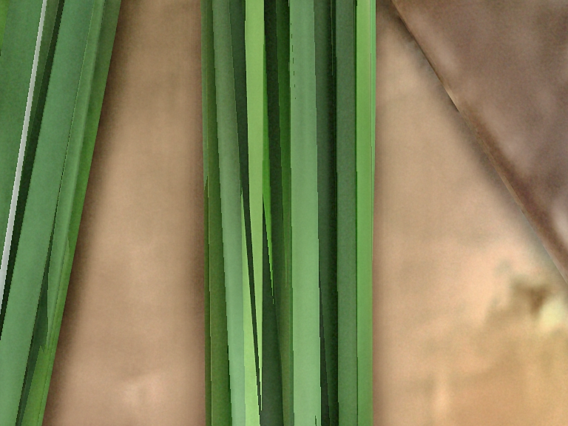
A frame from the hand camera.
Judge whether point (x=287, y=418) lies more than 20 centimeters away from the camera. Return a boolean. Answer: false
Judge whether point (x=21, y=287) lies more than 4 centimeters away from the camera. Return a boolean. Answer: true
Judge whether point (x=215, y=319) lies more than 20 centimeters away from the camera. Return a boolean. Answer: false
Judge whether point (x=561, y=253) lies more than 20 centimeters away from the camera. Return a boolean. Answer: false
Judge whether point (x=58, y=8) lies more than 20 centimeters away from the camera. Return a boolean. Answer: false
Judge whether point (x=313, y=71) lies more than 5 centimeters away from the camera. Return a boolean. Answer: true
